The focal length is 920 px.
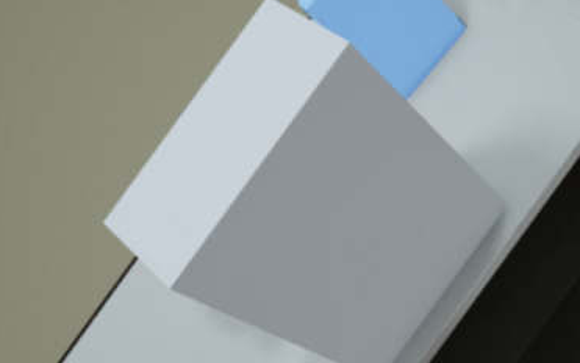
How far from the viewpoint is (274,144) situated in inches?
23.83

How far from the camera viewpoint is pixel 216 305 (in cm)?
64.5

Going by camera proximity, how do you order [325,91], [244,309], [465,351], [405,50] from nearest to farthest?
[325,91] → [244,309] → [405,50] → [465,351]

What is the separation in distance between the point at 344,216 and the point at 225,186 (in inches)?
4.48

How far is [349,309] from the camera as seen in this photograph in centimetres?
75.0

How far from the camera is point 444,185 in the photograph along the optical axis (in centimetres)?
75.3

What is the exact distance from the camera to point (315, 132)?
2.047ft

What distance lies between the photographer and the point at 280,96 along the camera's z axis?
61.9 centimetres

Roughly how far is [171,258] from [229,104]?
0.375 ft

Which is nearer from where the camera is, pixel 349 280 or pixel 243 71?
pixel 243 71

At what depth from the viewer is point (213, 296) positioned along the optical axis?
638 millimetres

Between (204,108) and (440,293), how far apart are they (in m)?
0.305

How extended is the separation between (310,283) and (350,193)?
78mm

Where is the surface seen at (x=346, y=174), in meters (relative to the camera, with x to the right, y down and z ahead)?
(0.041, -0.005, 0.666)

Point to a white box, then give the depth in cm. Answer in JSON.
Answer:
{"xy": [271, 165], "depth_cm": 61.2}

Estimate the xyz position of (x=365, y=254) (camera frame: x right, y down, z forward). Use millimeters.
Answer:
(59, 58, 728)

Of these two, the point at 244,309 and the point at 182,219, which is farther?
the point at 244,309

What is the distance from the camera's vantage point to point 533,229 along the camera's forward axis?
940 millimetres
